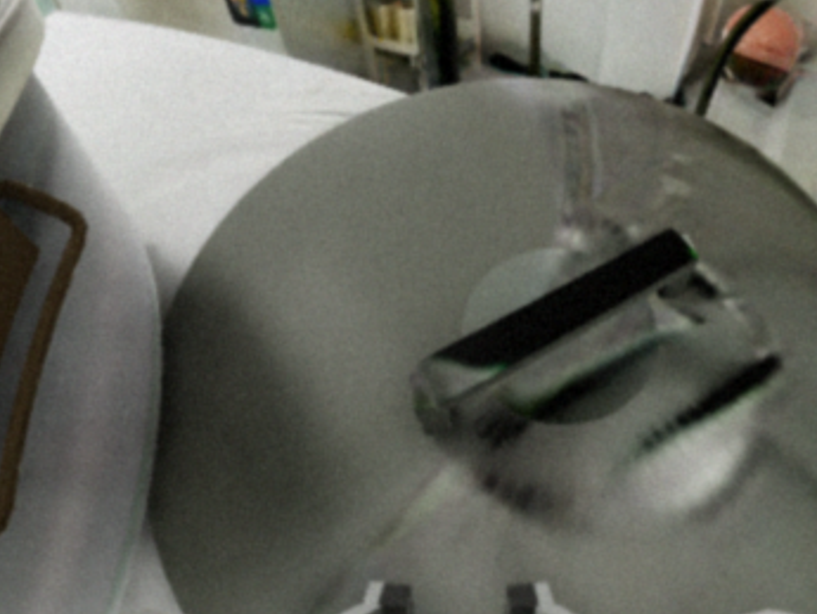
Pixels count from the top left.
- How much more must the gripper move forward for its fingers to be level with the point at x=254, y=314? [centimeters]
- About 9.3 centimeters.
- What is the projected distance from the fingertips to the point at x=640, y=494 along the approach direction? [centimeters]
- 3.0 centimeters.
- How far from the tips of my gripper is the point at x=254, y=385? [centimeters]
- Close to 13.8 centimeters.
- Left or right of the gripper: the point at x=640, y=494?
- Hmm, right.
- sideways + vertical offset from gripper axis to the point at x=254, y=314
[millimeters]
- Shift 109 millimeters left and 98 millimeters up.
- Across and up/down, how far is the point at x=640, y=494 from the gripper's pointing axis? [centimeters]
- It's 7.4 centimeters right and 2.6 centimeters up in the gripper's frame.
